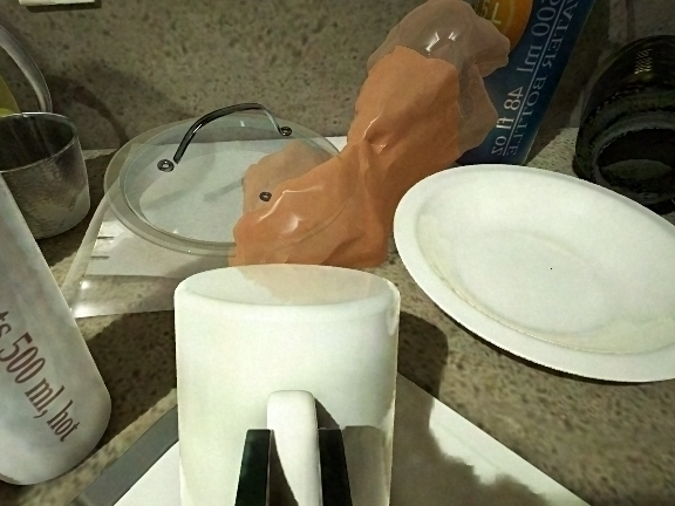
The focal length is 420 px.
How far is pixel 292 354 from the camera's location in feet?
0.45

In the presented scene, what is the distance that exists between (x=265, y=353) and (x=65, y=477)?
0.17 meters

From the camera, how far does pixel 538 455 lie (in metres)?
0.26

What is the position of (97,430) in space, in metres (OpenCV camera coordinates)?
(-0.137, 0.101, 0.226)

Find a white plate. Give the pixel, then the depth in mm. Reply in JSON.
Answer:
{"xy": [641, 277], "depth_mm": 351}

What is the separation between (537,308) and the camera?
0.33m

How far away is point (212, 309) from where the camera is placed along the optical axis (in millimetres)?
139

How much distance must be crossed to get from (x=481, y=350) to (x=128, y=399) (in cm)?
23.8

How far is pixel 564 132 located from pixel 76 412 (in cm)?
60.1

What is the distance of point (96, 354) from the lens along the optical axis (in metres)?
0.27

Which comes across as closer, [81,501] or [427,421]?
[81,501]

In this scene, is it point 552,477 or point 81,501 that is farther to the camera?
point 552,477

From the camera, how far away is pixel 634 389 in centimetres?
29.6

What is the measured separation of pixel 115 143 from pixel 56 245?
168 millimetres

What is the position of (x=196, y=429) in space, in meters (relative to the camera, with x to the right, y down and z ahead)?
(-0.052, 0.065, 0.150)

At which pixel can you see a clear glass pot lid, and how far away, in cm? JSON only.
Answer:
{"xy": [219, 187], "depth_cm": 33.2}

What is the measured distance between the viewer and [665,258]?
13.73 inches

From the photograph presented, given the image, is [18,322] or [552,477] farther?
[552,477]

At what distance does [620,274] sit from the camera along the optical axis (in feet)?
1.18
